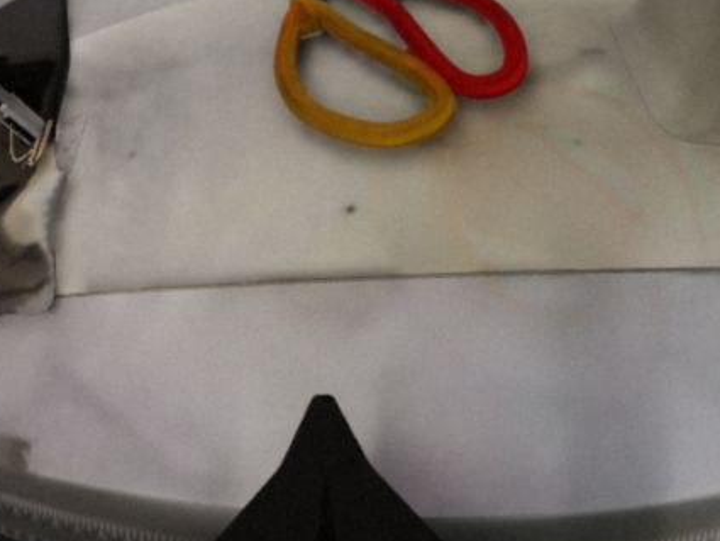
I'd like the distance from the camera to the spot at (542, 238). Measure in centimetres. 15.7 cm
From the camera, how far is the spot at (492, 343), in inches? 5.8 in
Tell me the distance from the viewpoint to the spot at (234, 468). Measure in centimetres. 14.3 cm
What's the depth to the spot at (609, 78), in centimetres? 17.7 cm
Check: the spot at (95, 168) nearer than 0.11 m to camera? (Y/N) N
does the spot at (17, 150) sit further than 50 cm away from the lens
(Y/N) N
